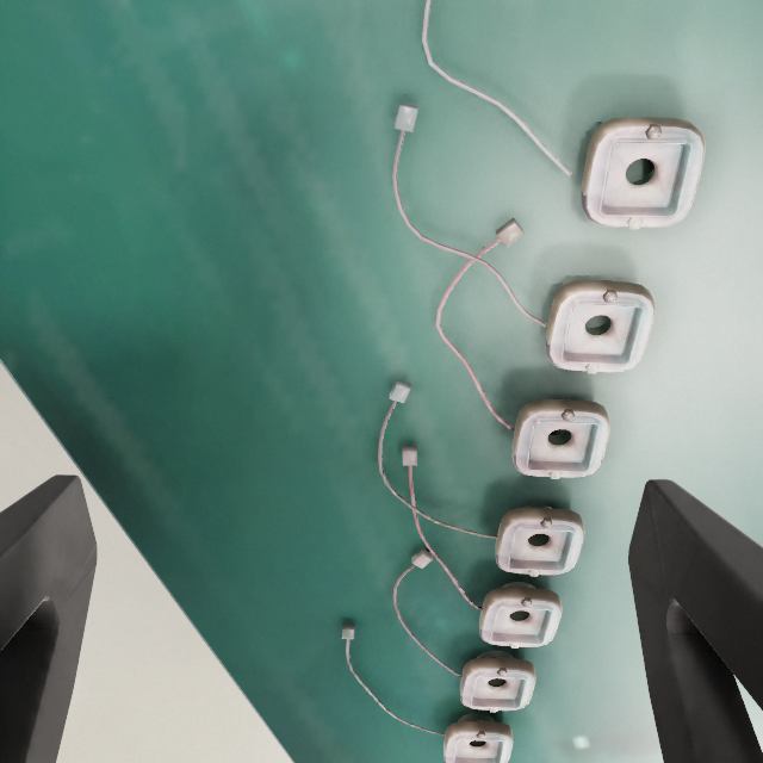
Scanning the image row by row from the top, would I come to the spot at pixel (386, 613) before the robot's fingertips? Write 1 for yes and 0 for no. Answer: 0.
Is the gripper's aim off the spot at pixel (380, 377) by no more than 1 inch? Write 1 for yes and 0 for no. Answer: 0
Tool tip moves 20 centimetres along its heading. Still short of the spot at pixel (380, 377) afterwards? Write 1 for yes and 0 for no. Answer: 0
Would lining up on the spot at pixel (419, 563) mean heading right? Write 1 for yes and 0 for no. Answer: 1
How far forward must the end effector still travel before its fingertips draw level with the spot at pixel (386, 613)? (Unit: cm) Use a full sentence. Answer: The axial distance from the jaws to the spot at pixel (386, 613) is 11.5 centimetres.
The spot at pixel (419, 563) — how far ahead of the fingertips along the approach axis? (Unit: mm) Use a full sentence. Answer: For the fingertips to be even with the spot at pixel (419, 563), the arm must advance 111 millimetres.
